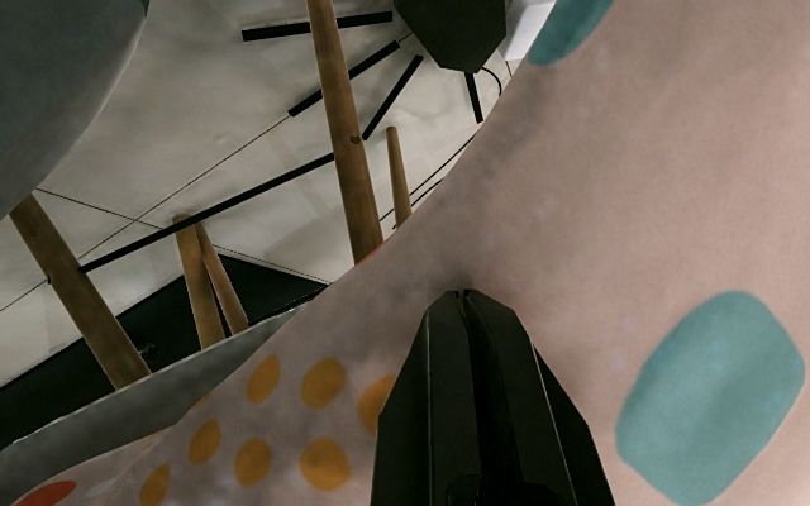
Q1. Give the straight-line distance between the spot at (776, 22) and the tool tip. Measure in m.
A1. 0.089 m

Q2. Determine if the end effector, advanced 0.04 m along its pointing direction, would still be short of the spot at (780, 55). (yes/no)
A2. no

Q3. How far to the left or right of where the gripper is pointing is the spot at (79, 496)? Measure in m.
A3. left: 0.140 m

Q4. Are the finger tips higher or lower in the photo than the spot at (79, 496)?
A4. higher

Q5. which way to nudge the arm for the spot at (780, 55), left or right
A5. right

